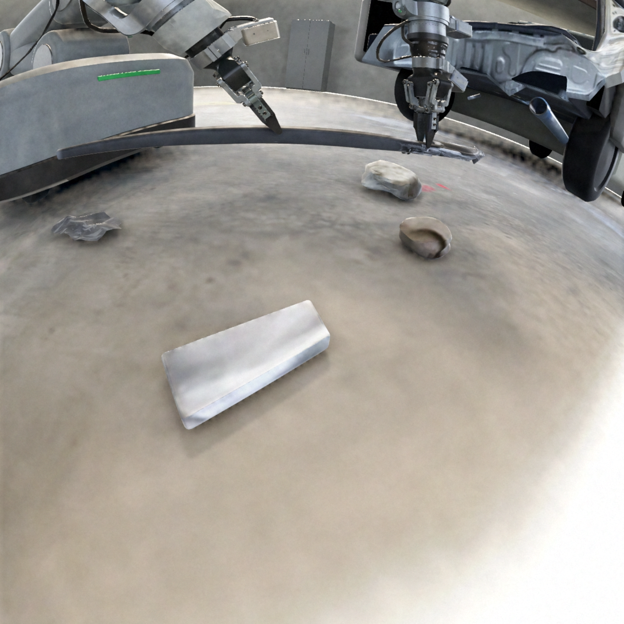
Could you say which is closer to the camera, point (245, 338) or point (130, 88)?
point (245, 338)

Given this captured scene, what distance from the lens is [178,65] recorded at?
0.510 meters

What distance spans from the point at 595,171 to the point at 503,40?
2.675ft

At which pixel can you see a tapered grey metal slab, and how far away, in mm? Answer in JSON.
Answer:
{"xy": [207, 380], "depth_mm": 197}

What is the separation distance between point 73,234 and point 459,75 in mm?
644

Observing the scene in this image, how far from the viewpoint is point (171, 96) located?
1.755 ft

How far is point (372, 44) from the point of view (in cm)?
158.7

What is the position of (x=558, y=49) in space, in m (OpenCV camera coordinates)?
(1.004, -1.070, 0.688)

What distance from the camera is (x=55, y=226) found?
355mm

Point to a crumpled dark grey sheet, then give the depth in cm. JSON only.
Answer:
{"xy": [87, 231], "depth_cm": 34.6}

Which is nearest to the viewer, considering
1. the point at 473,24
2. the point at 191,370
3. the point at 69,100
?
the point at 191,370

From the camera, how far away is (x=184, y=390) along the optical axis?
188 mm

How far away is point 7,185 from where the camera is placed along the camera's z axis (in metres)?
0.317

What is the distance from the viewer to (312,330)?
242mm

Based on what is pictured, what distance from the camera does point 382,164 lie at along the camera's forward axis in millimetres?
550

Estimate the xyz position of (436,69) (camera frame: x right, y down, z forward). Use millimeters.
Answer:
(195, -379, 369)

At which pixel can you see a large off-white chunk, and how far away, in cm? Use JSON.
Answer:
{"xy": [390, 178], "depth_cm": 51.0}

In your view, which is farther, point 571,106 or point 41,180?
point 571,106

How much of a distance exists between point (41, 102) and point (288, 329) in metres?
0.523

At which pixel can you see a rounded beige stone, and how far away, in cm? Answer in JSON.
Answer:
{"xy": [427, 238], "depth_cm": 36.3}

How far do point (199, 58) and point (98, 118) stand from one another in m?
0.291
